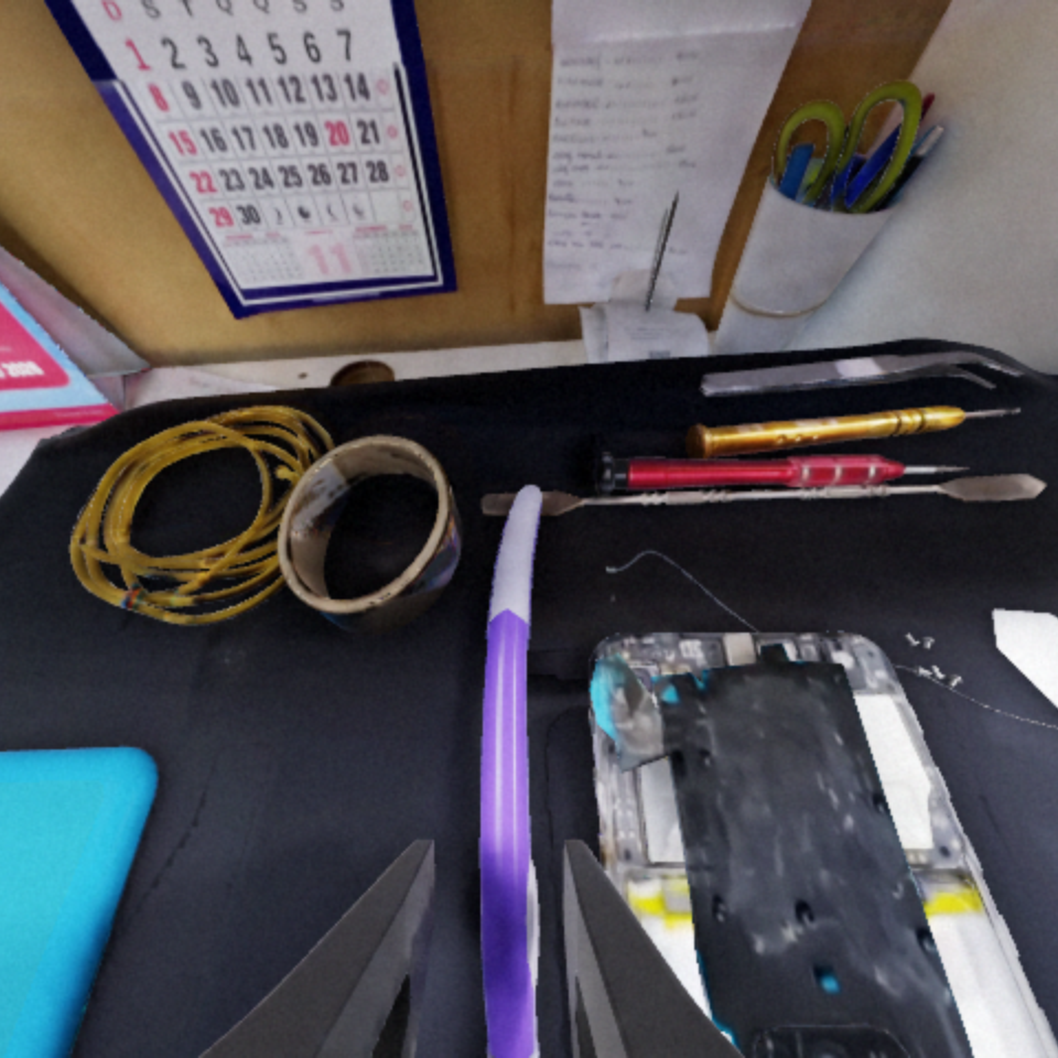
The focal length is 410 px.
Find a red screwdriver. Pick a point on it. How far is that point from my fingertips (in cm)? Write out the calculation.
Where the fingertips would meet: at (499, 872), depth ≈ 6.7 cm
Red screwdriver: at (649, 474), depth ≈ 11.8 cm
Forward = object depth − fingertip depth = 11.8 − 6.7 = 5.1 cm
Right of the fingertips ≈ 4.0 cm
Down from the fingertips ≈ -7.2 cm
Straight-line distance = √(forward² + right² + down²) = √(5.1² + 4.0² + (-7.2)²) = 9.7 cm
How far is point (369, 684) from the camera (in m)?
0.10
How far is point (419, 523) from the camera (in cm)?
12.2
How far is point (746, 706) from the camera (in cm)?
8.4
